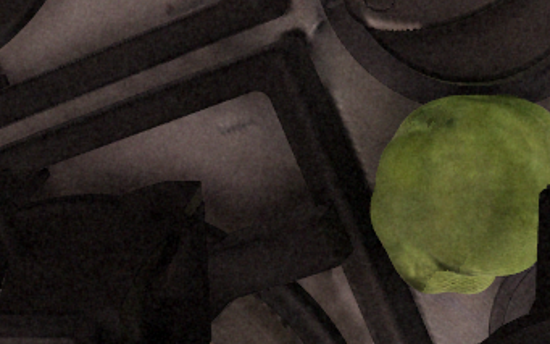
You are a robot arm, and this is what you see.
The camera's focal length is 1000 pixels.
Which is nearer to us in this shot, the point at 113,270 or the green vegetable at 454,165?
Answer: The point at 113,270
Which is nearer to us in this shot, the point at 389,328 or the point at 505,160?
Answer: The point at 505,160
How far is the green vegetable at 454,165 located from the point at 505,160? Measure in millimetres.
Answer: Approx. 8mm
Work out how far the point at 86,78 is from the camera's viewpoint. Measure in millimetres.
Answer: Approx. 193mm
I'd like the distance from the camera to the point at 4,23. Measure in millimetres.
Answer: Approx. 190mm
